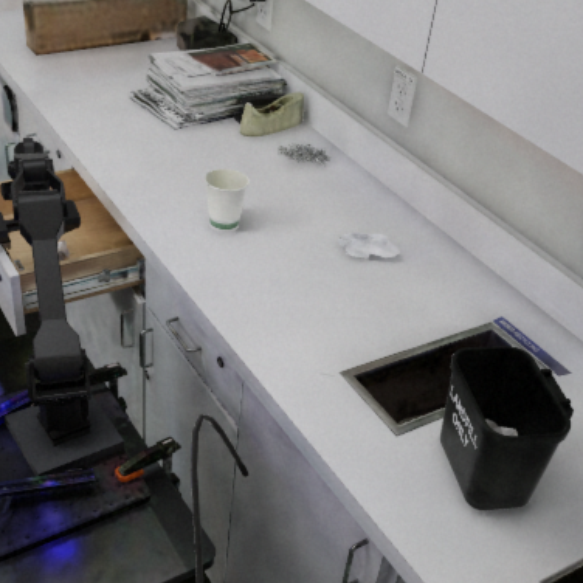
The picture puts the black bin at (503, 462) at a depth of 1.2 m.
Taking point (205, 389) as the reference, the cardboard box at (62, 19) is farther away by 0.7 m.
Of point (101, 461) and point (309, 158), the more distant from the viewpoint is point (309, 158).
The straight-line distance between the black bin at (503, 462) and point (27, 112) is 1.7 m.
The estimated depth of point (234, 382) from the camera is 1.6 m.
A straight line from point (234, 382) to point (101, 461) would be 0.3 m long.
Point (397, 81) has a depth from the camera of 1.9 m.
